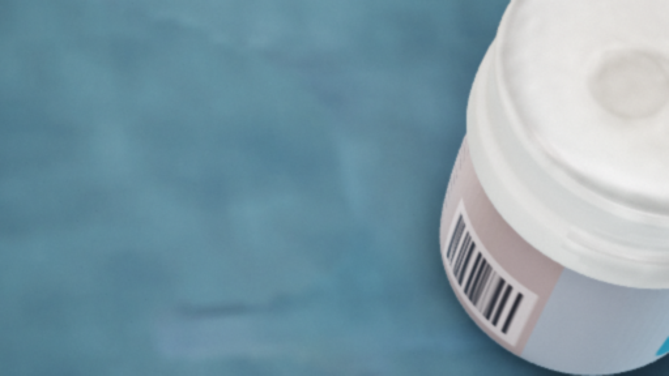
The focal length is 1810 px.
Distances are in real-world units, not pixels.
If I drew a straight line from pixel column 606, row 307 to pixel column 640, row 118, how long would it be? Answer: 4.8cm
Find the depth of pixel column 456, row 242. Answer: 41.3cm
Please estimate how far pixel column 622, row 125 lies from pixel column 648, row 101. Answer: 0.8cm
Distance of pixel column 595, row 34 from the lens? Answer: 37.2cm
At what distance from the camera does pixel column 640, row 118 appear? Answer: 36.3cm
